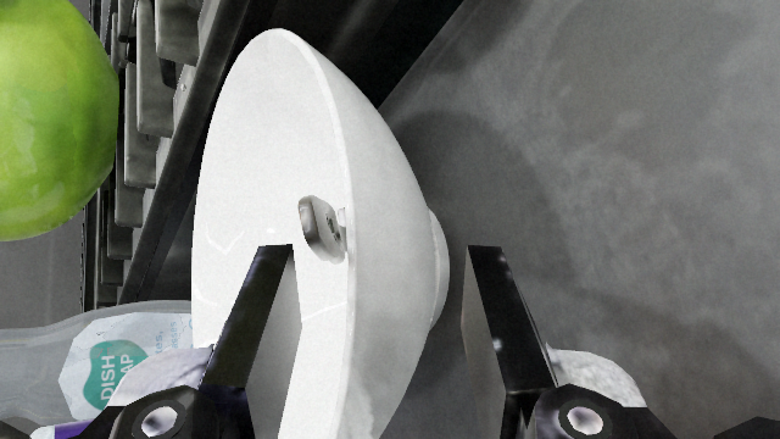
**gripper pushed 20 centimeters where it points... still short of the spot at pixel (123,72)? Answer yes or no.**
yes

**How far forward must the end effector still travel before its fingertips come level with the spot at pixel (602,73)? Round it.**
approx. 7 centimeters

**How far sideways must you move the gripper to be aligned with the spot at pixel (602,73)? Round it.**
right by 7 centimeters

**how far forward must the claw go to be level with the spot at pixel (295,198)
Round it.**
approx. 15 centimeters

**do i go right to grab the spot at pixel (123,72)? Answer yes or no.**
no

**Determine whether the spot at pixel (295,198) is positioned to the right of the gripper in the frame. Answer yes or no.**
no

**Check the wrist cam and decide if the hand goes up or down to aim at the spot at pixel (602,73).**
up

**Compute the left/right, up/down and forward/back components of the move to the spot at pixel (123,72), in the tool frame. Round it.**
left by 20 centimeters, down by 3 centimeters and forward by 31 centimeters

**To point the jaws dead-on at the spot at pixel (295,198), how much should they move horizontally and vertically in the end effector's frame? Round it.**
left by 5 centimeters and down by 5 centimeters

